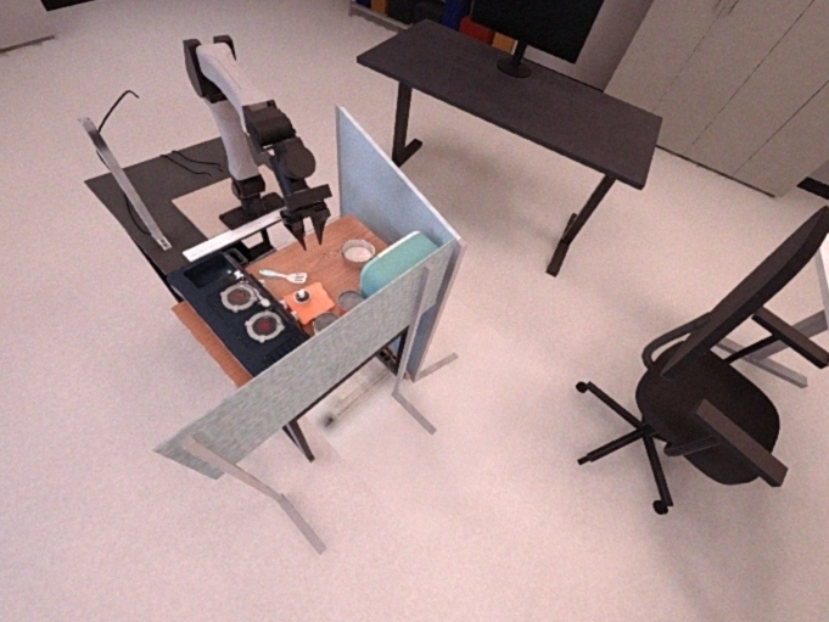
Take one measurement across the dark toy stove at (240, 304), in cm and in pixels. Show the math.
True size ~ 18.2 cm
Edge pixels: (211, 331), (265, 284)
Size in the image = sqrt((265 - 211)**2 + (331 - 284)**2) = 72 px
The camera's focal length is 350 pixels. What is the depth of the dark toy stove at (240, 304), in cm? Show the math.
Distance = focal length * true size / size in the image = 350 * 18.2 / 72 = 88.5 cm
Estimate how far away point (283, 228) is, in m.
2.047
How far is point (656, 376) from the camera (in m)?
1.334
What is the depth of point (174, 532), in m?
1.241
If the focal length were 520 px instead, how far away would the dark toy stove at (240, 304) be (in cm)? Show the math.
Distance = focal length * true size / size in the image = 520 * 18.2 / 72 = 131.4 cm
